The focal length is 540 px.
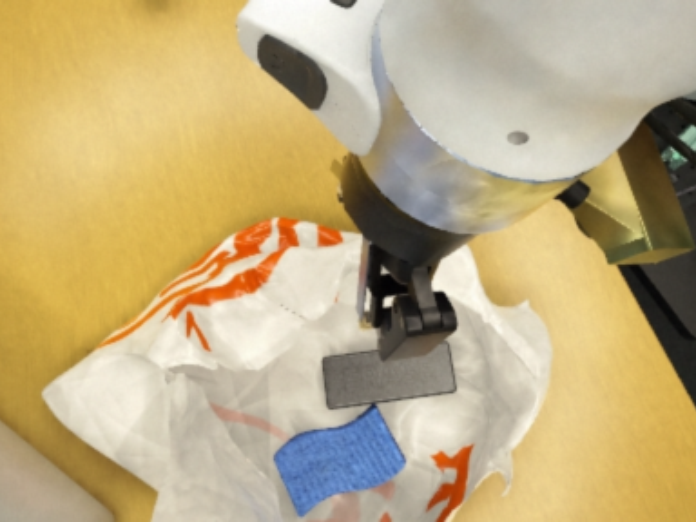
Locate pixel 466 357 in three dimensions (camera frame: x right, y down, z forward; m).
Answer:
(0.120, 0.098, 0.540)

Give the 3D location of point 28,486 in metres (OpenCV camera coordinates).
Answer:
(-0.265, 0.187, 0.452)

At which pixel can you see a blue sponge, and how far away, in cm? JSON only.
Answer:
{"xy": [338, 450], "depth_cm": 50.9}

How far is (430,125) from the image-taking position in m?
0.152

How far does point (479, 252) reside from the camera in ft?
1.901

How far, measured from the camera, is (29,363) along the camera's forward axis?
0.546 meters

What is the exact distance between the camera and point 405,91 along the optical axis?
0.499ft

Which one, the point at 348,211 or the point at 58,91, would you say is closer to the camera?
the point at 348,211

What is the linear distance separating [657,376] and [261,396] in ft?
1.330

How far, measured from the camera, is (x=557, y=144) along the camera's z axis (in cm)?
14.3

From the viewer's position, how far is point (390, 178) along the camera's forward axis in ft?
0.609

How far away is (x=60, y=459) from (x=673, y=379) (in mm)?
619

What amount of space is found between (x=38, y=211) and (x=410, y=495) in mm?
484

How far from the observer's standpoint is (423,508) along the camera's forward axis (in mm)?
515

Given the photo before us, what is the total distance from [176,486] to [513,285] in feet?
1.250

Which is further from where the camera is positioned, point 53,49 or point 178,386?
point 53,49

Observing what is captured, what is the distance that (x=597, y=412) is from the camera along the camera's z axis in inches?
21.38

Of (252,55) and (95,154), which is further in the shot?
(95,154)
